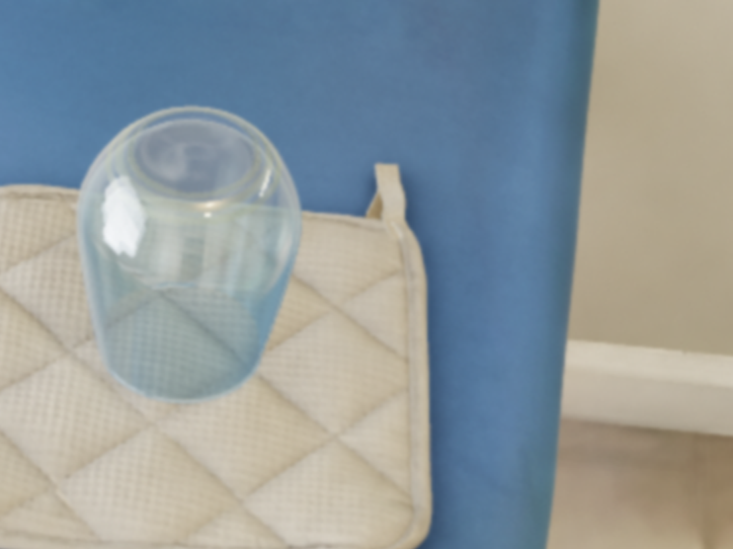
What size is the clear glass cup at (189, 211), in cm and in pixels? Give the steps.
True size ≈ 12.2 cm
Opposite edges: (189, 107), (189, 403)
Size in the image = 403 - 107 = 296 px
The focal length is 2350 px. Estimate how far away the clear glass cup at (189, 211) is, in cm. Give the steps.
Distance = focal length * true size / size in the image = 2350 * 12.2 / 296 = 96.9 cm
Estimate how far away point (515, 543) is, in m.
0.943
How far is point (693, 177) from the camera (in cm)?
203.2
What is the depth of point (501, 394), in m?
0.999
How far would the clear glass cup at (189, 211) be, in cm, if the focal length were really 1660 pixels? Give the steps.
Distance = focal length * true size / size in the image = 1660 * 12.2 / 296 = 68.4 cm
